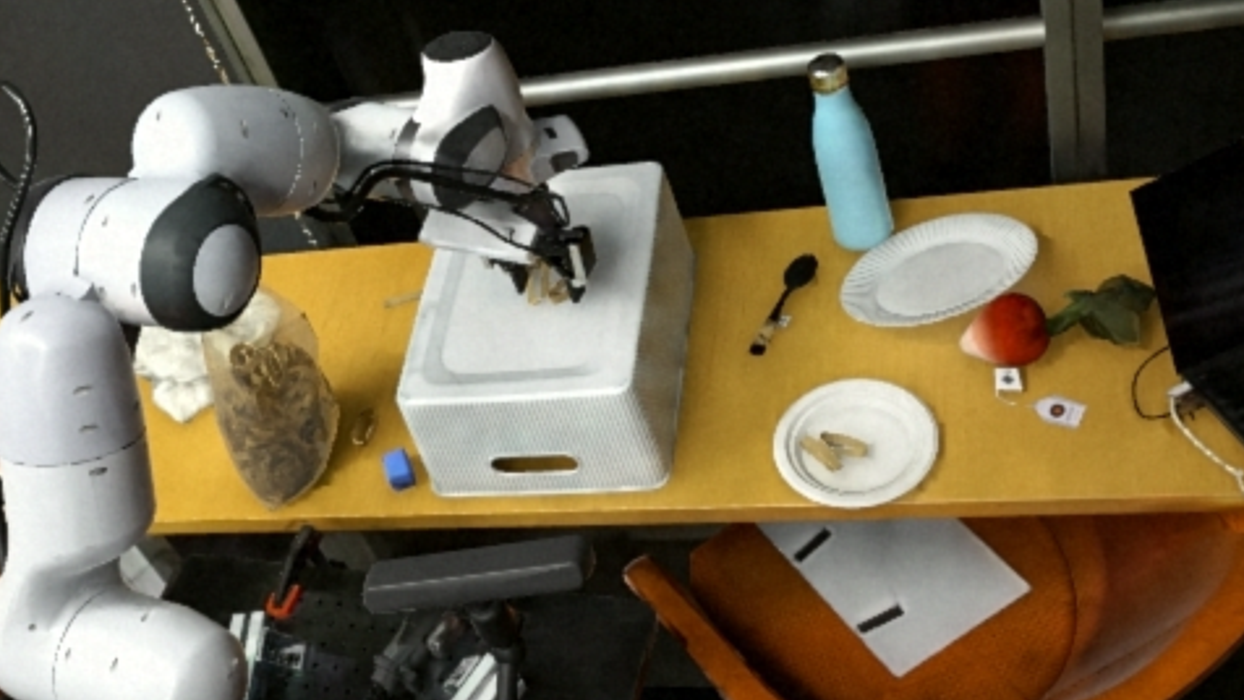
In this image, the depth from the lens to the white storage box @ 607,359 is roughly 1.6m.
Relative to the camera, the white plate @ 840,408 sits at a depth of 1.7m.
